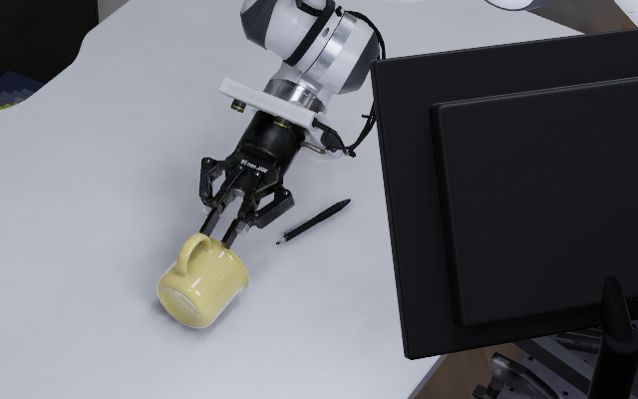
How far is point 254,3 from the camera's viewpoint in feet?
6.435

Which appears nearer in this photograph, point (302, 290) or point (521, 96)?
point (521, 96)

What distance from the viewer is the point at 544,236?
1.245 m

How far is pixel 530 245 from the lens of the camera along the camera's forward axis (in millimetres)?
1242

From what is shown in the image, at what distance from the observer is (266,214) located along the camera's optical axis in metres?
1.996

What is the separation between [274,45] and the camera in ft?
6.495

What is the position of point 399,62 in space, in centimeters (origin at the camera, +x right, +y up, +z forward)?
(6.3, 10.7, 122.5)

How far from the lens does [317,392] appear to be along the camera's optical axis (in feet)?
6.455

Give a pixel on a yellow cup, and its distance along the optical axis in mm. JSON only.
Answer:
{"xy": [199, 285], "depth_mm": 1979}

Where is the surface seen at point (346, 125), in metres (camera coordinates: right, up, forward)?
(0.041, 0.112, 2.354)

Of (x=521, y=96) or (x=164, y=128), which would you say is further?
(x=164, y=128)

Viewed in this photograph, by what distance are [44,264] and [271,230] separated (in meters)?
0.316

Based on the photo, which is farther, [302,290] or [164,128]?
[164,128]

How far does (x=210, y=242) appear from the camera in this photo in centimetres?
200.4

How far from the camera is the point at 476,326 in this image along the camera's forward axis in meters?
1.233

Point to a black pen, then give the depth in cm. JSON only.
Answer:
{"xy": [321, 216], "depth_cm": 218.9}

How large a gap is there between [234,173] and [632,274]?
844mm

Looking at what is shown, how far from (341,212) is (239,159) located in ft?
0.756

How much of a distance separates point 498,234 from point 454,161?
0.070 m
